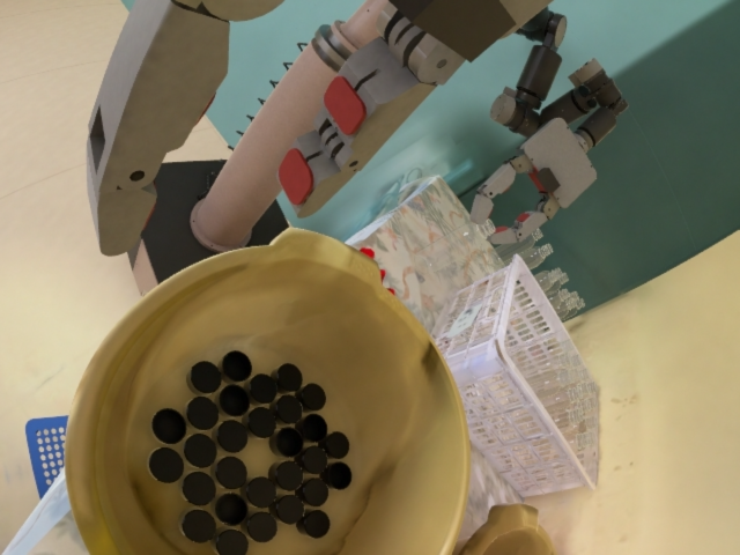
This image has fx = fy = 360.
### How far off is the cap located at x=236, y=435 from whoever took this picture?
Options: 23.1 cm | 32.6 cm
32.6 cm

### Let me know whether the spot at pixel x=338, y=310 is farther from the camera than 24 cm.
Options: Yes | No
Yes

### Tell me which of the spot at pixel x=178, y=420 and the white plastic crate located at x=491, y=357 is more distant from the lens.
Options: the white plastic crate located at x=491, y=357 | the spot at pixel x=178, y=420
the white plastic crate located at x=491, y=357

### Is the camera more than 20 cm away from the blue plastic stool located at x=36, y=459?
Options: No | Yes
Yes

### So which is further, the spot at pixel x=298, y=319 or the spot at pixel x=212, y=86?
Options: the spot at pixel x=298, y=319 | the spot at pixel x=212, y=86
the spot at pixel x=298, y=319

